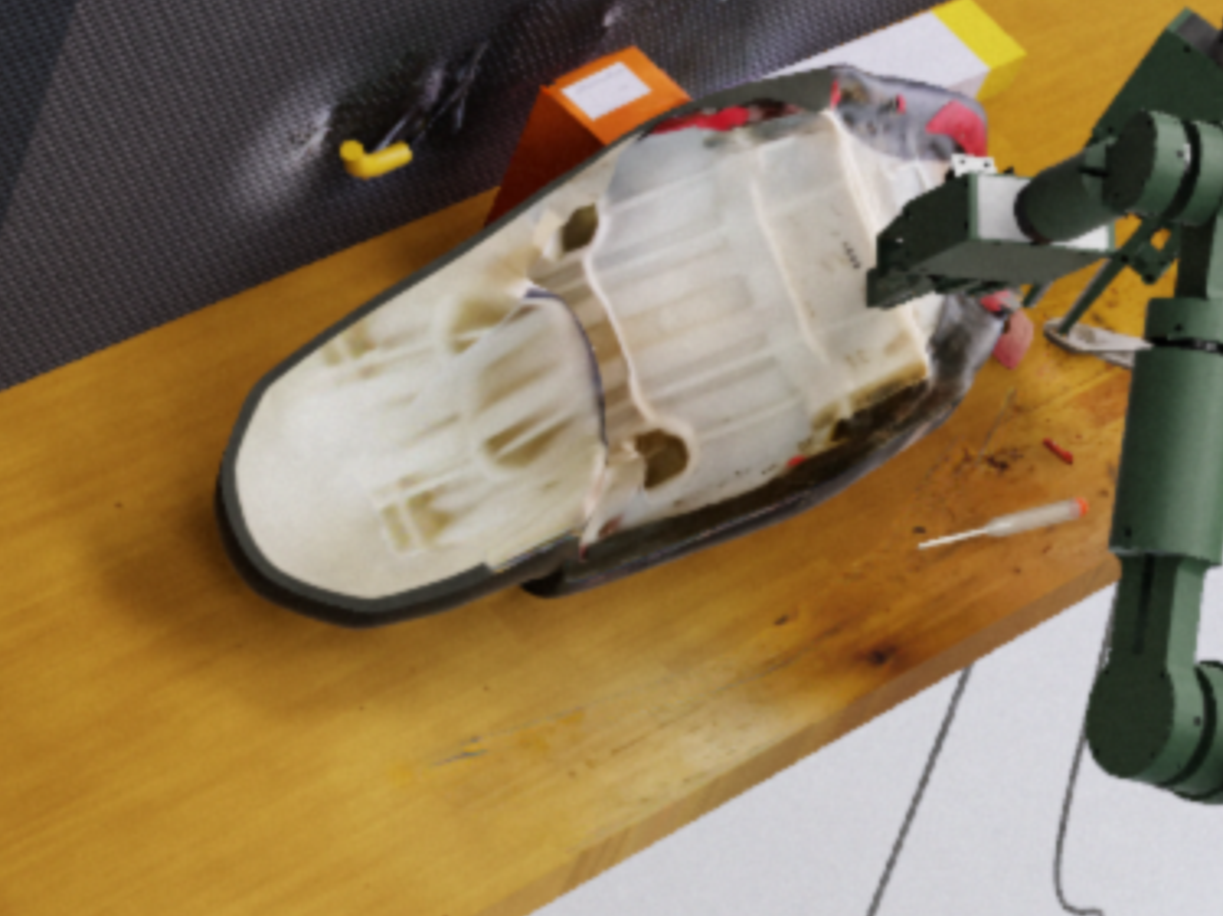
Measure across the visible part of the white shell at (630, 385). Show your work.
Actual size: about 23.0 cm
Edges: (534, 193), (710, 545)
Apparent size = sqrt((710 - 534)^2 + (545 - 193)^2) = 394 px
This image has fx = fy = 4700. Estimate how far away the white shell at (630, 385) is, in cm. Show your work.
Depth = focal length * actual size / apparent size = 4700 * 23.0 / 394 = 274.4 cm
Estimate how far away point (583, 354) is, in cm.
271.9
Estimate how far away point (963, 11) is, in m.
3.264
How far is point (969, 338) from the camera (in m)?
2.943
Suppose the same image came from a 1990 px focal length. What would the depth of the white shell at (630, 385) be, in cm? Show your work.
Depth = focal length * actual size / apparent size = 1990 * 23.0 / 394 = 116.2 cm
